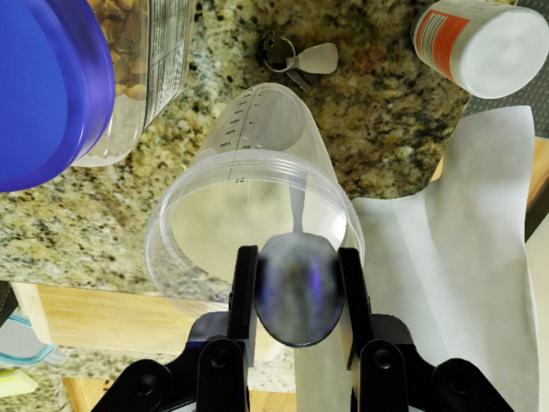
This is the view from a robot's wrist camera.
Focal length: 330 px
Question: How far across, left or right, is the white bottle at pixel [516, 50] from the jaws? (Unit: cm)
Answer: The TCP must translate sideways to align with the white bottle at pixel [516, 50], by 12.5 centimetres right.

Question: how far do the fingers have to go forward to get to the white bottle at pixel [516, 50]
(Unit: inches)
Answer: Projected onto the approach axis, the distance from the fingertips to the white bottle at pixel [516, 50] comes to 4.2 inches.

